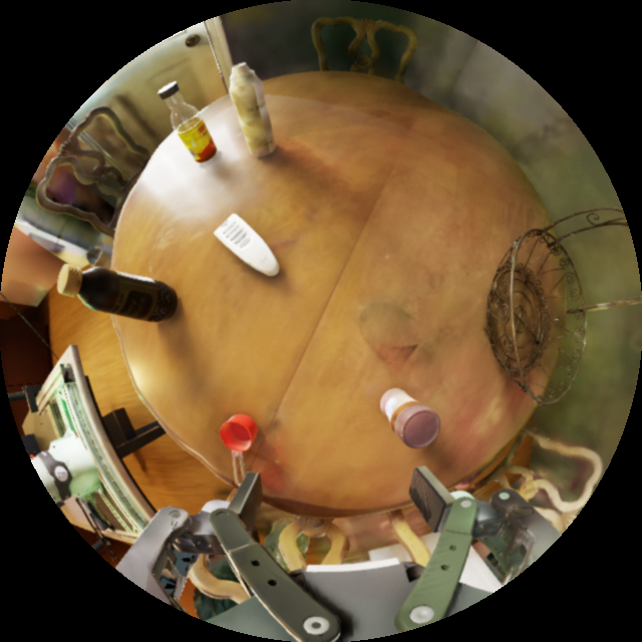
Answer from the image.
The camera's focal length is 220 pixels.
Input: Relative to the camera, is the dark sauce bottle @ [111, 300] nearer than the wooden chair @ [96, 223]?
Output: Yes.
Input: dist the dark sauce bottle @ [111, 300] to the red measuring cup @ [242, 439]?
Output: 278 millimeters.
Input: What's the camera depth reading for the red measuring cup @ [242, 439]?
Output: 306 millimeters.
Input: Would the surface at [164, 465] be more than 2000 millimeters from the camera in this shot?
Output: No.
